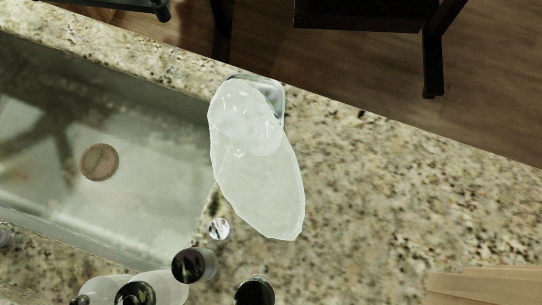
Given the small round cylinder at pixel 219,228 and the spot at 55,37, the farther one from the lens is the spot at 55,37.
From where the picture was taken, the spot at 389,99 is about 193.8 cm away.
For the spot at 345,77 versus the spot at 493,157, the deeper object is the spot at 345,77.
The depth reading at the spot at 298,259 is 87.3 cm.
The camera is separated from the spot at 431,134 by 94.2 cm.
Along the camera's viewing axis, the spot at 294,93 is 96.7 cm out.
